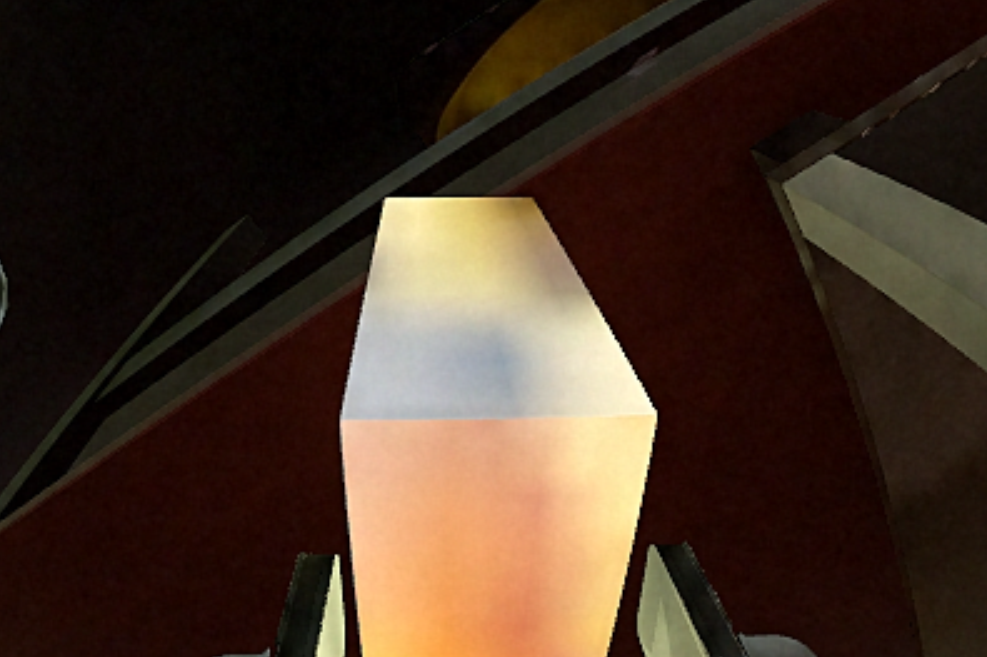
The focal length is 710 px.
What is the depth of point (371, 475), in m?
0.095
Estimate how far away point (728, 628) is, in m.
0.093
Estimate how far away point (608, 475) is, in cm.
9.5
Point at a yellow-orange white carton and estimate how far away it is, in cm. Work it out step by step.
Position in the image: (468, 545)
Edge pixels: (344, 483), (644, 483)
Apparent size = 644 - 344 = 300 px
Physical size ≈ 4.2 cm
Depth = focal length · physical size / apparent size = 710 · 4.2 / 300 = 9.9 cm
